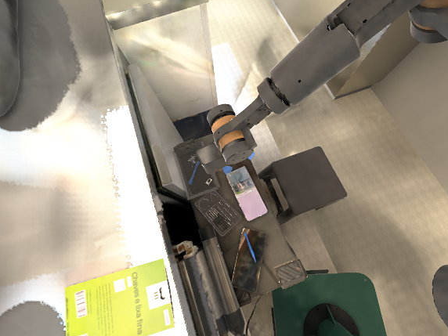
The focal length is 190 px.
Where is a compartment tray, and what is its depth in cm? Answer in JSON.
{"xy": [203, 207], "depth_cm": 61.5}
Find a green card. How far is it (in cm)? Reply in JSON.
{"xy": [134, 291], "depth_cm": 34.1}
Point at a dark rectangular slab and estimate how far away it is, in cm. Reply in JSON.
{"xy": [248, 272], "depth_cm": 54.6}
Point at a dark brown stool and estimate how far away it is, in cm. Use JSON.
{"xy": [300, 176], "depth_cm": 92.1}
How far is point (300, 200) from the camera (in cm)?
88.6
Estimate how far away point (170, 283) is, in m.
0.344
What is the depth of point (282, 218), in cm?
102.6
